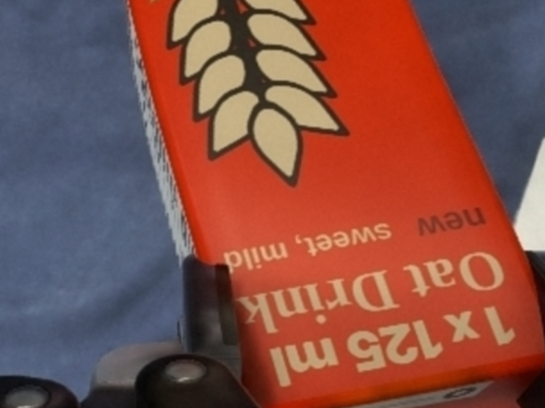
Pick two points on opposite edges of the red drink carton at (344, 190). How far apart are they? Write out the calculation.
True size ≈ 5.0 cm
Endpoints: (172, 235), (480, 155)
Size in pixels = √((480 - 172)² + (235 - 155)²) = 318 px
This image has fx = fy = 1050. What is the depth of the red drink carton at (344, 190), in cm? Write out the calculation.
Distance from the camera = focal length × true size / size in pixels = 1050 × 5.0 / 318 = 16.5 cm
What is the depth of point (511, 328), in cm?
15.2
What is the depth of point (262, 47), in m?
0.176
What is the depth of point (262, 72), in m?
0.174
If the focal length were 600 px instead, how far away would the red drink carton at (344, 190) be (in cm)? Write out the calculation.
Distance from the camera = focal length × true size / size in pixels = 600 × 5.0 / 318 = 9.4 cm
